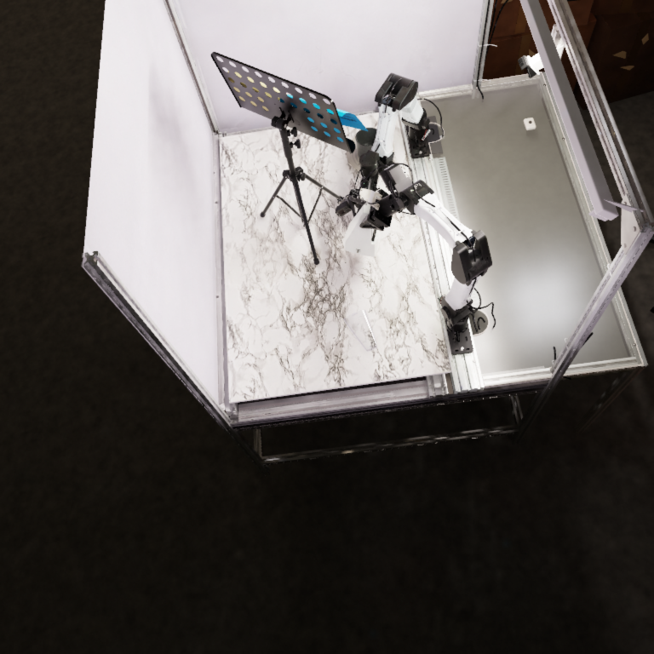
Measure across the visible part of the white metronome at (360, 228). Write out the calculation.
Real span ≈ 10.0 cm
Endpoints: (349, 225), (379, 233)
Span in the image = sqrt((379 - 349)^2 + (233 - 225)^2) = 31 px
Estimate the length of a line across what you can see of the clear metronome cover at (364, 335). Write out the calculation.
Real span ≈ 14.1 cm
Endpoints: (353, 313), (372, 350)
Span in the image = sqrt((372 - 353)^2 + (350 - 313)^2) = 42 px
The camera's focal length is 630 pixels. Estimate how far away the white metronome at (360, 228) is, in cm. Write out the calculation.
Distance = focal length * real span / span in the image = 630 * 10.0 / 31 = 203.2 cm
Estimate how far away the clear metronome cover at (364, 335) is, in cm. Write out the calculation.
Distance = focal length * real span / span in the image = 630 * 14.1 / 42 = 211.5 cm
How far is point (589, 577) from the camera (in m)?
2.36
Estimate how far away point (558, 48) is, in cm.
155.4
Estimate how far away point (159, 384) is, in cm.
288.4
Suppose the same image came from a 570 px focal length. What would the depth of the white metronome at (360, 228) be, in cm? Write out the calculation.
Distance = focal length * real span / span in the image = 570 * 10.0 / 31 = 183.9 cm
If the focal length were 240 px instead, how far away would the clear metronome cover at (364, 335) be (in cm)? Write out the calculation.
Distance = focal length * real span / span in the image = 240 * 14.1 / 42 = 80.6 cm
